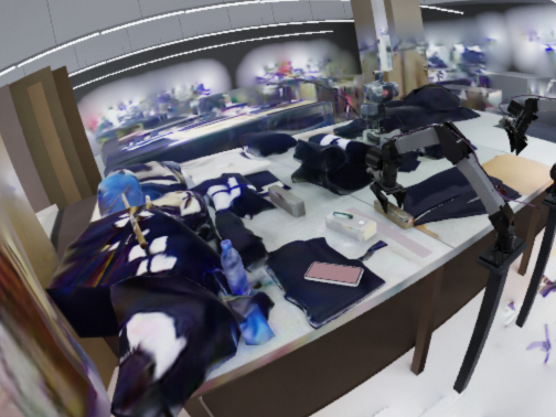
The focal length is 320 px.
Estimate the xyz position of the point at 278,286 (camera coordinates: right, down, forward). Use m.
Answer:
(0.002, 0.241, 0.983)

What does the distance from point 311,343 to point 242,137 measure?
5.479ft

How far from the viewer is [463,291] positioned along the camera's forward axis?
1.540m

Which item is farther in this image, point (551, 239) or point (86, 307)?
point (551, 239)

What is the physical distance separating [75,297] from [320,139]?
1.386m

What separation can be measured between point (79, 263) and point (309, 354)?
1070 mm

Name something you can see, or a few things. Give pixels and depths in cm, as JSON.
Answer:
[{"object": "mottled rectangular block", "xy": [396, 212], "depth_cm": 117.9}]

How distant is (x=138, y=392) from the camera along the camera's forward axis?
0.586m

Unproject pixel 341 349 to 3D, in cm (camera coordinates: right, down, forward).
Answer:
(30.0, 65.2, 139.2)

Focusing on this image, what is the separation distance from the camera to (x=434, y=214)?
117.5 centimetres

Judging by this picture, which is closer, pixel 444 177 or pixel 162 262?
pixel 162 262

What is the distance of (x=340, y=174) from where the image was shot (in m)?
1.494

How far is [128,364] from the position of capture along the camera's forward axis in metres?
0.628

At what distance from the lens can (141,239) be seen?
739 millimetres

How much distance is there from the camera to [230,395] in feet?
4.108

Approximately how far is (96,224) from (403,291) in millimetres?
1535

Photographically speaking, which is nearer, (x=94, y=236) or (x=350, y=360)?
(x=94, y=236)

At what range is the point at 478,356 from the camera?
108.2cm
